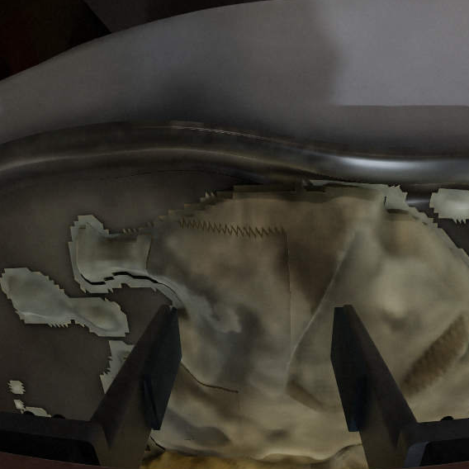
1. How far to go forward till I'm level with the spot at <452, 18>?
~5.3cm.
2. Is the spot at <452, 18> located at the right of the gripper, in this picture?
Yes.
